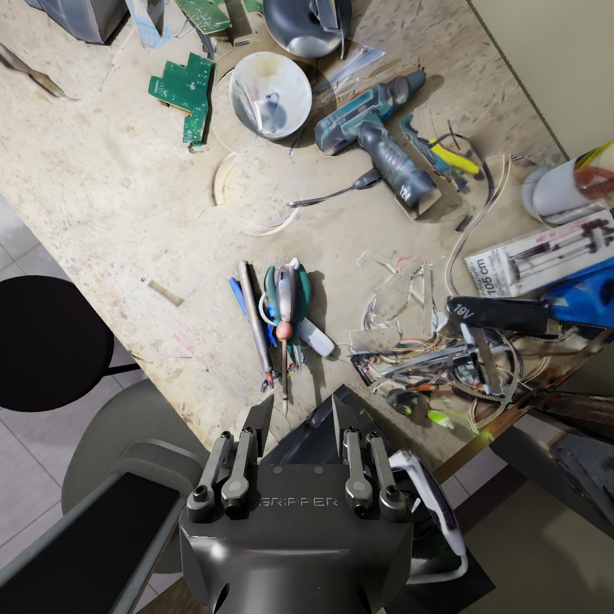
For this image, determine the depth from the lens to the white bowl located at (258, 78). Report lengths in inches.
I'd estimate 13.7 inches.

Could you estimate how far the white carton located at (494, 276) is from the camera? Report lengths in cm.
Approximately 35.8 centimetres.

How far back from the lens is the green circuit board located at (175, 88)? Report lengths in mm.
Its depth is about 341 millimetres.

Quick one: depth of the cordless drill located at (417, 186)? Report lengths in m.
Depth: 0.345 metres.

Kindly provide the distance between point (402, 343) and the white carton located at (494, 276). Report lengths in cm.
Best guess: 17.0 centimetres.

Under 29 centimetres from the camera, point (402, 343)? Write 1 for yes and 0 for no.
0

